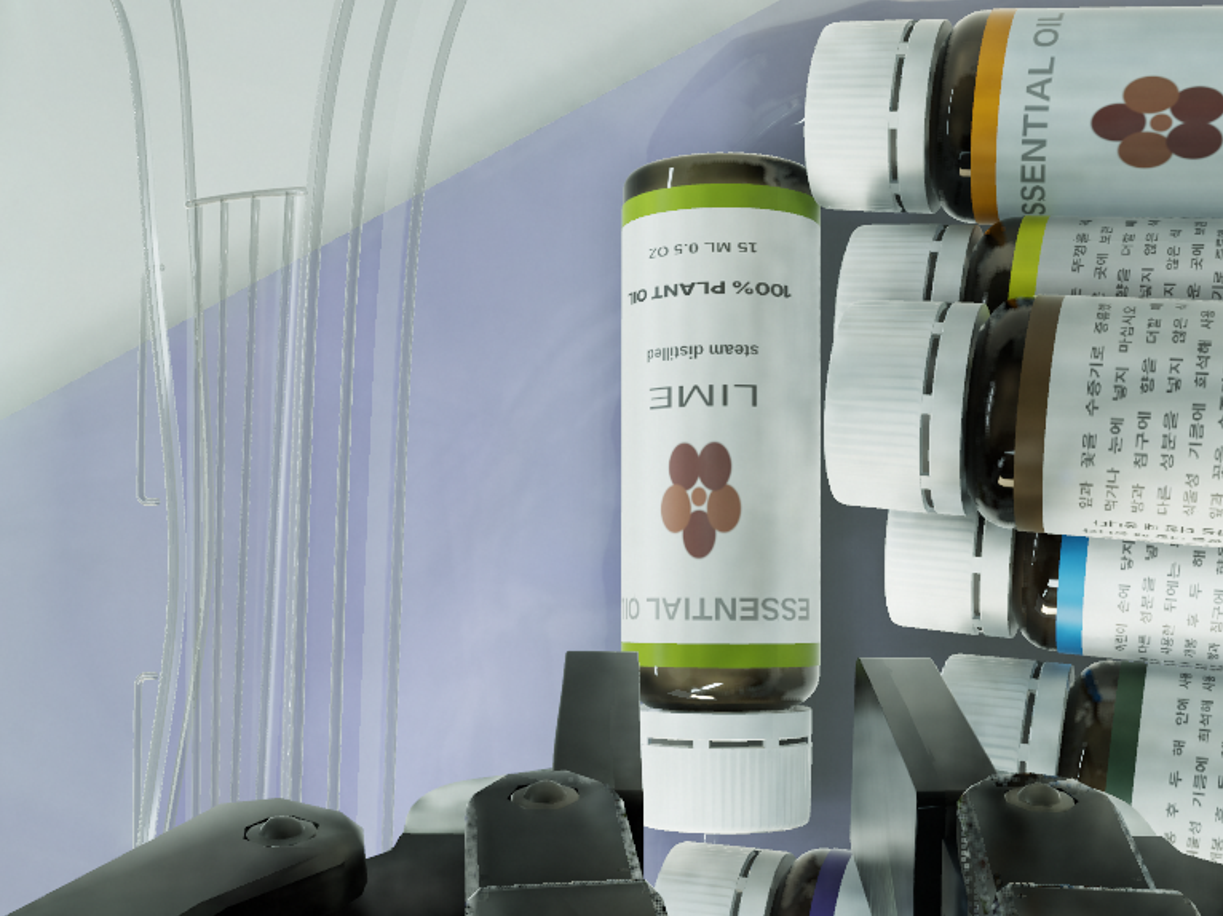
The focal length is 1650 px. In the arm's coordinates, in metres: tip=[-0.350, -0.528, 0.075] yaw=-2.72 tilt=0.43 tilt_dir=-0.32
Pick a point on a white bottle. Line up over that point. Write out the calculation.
White bottle: at (754, 576)
Spot straight below the gripper: (792, 736)
Gap right in the picture: about -0.003 m
Gap up in the picture: about 0.018 m
Picture right, in the arm's axes = (cos(yaw), sin(yaw)) = (cos(-2.72), sin(-2.72)) = (-0.912, -0.409)
Picture up, in the arm's axes = (-sin(yaw), cos(yaw)) = (0.409, -0.912)
Move = gap right * picture right + gap up * picture up = -0.003 * (-0.912, -0.409) + 0.018 * (0.409, -0.912) = (0.010, -0.015) m
Goal = tip + move = (-0.350, -0.528) + (0.010, -0.015) = (-0.340, -0.543) m
Length of the move = sqrt(0.010^2 + (-0.015)^2) = 0.018 m
Lined up to begin with (within 0.02 m)? 0.018 < 0.02, so yes
